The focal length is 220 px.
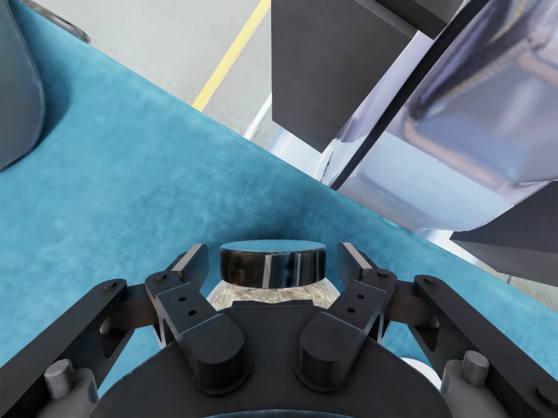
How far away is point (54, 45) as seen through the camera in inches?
6.66

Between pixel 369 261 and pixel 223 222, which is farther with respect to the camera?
pixel 223 222

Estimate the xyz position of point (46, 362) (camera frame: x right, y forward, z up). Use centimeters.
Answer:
(-6.1, 5.8, -4.0)

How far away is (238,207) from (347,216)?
0.086 metres

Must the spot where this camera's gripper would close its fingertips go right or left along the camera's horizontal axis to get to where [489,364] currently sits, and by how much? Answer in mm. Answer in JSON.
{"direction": "right", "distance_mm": 59}

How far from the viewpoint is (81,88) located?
0.169 m

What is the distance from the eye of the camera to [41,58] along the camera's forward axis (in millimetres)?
168

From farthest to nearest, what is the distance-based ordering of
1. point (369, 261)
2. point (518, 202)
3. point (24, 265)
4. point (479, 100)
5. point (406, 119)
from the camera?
1. point (518, 202)
2. point (406, 119)
3. point (479, 100)
4. point (24, 265)
5. point (369, 261)

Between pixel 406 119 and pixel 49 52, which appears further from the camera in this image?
pixel 406 119

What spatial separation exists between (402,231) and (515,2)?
23.1 cm

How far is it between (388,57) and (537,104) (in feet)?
0.472

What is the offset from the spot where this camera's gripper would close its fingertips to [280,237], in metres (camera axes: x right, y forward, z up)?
(0.005, 0.018, 0.009)

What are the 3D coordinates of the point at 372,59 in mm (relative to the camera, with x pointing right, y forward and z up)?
(93, 217, 148)

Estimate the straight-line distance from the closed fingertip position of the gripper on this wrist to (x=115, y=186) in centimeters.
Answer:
13.1

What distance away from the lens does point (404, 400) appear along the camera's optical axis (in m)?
0.049

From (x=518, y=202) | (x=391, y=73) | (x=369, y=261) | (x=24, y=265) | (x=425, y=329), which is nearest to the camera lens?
(x=425, y=329)

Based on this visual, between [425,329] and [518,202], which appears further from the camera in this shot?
[518,202]

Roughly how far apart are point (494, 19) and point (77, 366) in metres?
0.388

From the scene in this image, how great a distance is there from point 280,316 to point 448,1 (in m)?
0.250

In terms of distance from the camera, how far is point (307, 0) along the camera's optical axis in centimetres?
20.2

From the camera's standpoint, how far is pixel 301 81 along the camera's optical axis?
1.033 feet

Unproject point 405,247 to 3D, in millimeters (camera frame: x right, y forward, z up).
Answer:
(100, 172, -30)

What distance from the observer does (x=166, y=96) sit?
170 mm

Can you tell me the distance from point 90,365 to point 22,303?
0.525 ft

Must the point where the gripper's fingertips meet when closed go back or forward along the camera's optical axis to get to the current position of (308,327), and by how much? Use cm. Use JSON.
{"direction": "back", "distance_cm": 9.2}

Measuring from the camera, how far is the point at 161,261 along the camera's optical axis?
0.546 ft

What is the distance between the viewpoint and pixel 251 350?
0.203 ft
